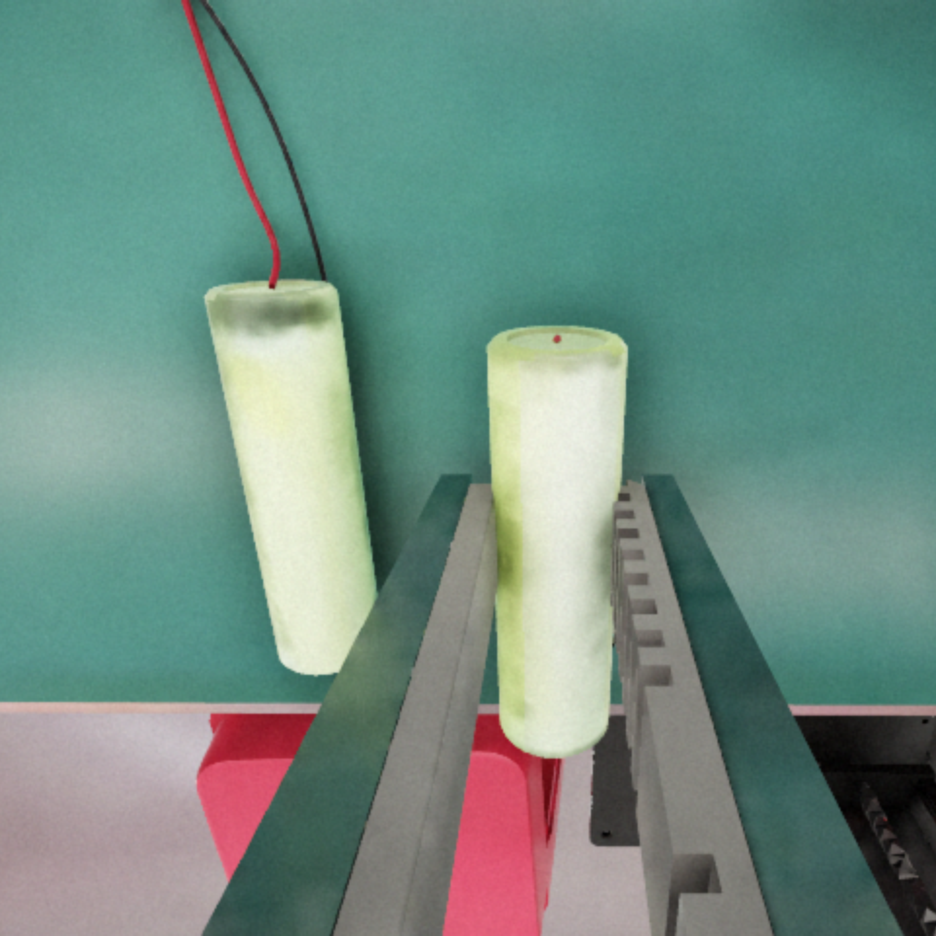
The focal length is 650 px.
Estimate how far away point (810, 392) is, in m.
0.089
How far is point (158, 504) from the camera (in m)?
0.095
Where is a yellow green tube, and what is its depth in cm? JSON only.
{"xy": [550, 712], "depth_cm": 7.8}
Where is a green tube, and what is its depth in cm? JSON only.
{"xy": [254, 351], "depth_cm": 7.2}
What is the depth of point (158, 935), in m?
1.273
